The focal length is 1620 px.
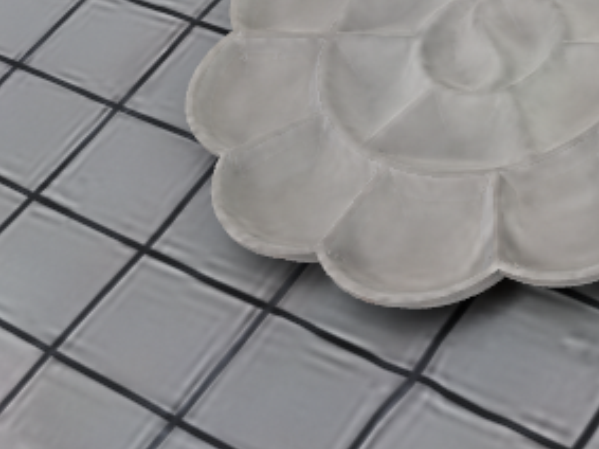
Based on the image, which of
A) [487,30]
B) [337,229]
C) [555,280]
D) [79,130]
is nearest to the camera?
[555,280]

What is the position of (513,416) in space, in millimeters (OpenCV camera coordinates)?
(51, 45, 382)

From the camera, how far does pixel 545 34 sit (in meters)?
0.442

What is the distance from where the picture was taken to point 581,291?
0.398 metres

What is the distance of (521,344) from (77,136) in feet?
0.546

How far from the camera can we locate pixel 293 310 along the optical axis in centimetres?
42.3

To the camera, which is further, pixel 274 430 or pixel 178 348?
pixel 178 348

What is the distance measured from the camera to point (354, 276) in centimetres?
41.0

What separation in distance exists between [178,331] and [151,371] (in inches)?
0.53

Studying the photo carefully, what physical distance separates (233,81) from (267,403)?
111mm

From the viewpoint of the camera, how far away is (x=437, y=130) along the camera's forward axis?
0.435m

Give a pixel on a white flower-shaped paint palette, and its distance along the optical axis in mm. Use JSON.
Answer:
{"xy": [545, 68], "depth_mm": 429}

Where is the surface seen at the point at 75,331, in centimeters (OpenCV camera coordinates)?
(-6.1, 2.9, 44.2)

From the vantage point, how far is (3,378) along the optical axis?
44.0 cm

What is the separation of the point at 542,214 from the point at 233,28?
0.121 meters

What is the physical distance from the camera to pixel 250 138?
45.9 cm

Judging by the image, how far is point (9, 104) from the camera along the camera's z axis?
0.512m
